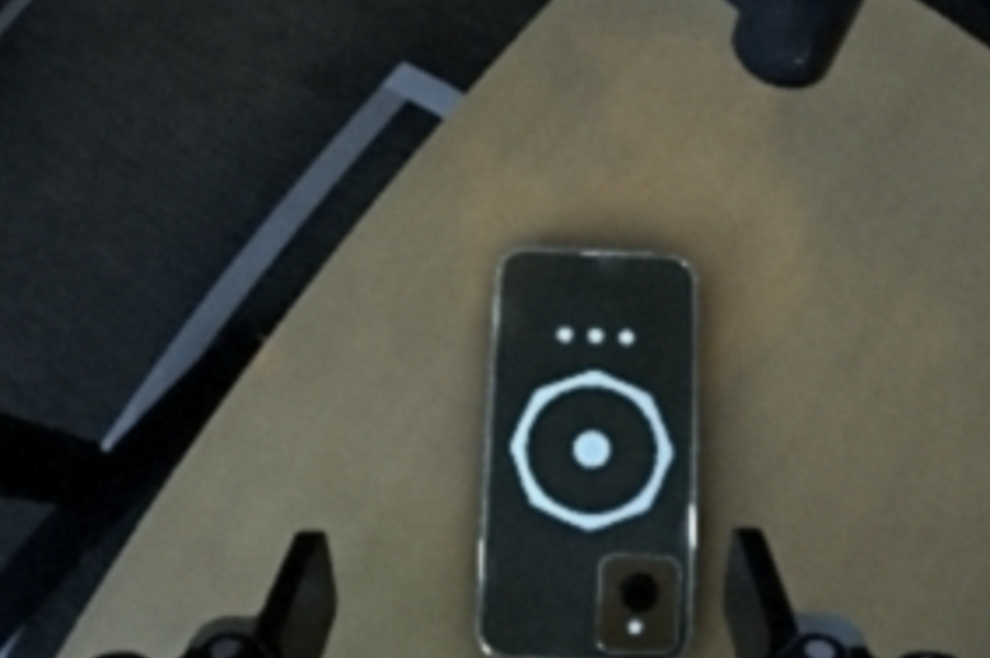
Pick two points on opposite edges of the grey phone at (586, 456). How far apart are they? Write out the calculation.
Real size ≈ 7.3 cm
Opposite edges: (486, 453), (695, 461)
Size in the image = √((695 − 486)² + (461 − 453)²) = 209 px
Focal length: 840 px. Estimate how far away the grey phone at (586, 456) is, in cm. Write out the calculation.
Depth = focal length × real size ÷ size in the image = 840 × 7.3 ÷ 209 = 29.3 cm
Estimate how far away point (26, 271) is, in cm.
108.8
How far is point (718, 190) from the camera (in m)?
0.32
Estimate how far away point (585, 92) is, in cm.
32.7
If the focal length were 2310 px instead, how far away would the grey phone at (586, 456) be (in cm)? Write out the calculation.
Depth = focal length × real size ÷ size in the image = 2310 × 7.3 ÷ 209 = 80.7 cm
